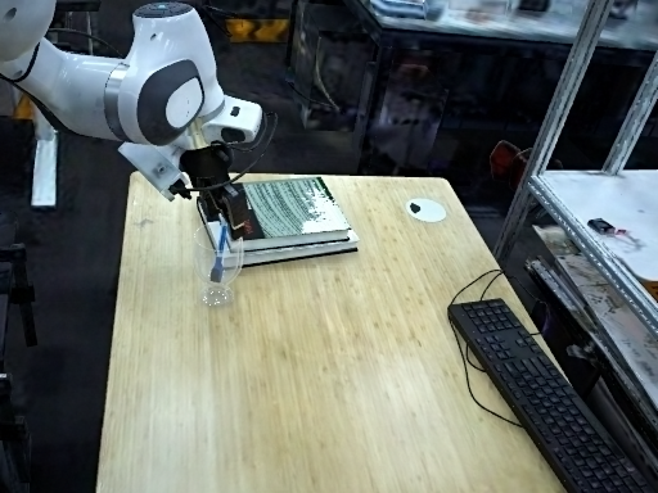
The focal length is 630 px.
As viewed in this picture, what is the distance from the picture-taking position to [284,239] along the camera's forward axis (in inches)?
47.83

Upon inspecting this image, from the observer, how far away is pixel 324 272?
4.022 feet

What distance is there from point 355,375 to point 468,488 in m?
0.244

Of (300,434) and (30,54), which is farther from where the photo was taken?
(300,434)

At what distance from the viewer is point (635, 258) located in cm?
143.5

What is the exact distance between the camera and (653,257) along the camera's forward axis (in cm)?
145.0

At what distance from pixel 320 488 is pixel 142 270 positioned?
52.8 cm

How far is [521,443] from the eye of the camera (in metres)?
0.968

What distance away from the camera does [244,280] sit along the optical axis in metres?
1.177

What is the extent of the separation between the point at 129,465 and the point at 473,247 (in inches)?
32.45

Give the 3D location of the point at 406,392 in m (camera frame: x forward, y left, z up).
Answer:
(1.018, -0.125, -0.234)

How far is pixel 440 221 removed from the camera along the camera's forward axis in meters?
1.422

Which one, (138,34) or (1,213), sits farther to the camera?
(1,213)

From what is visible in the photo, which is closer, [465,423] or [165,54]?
[165,54]

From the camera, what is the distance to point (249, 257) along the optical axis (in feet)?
3.946

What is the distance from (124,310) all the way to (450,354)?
0.563m

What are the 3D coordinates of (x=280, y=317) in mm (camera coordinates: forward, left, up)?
(1113, 84, -125)
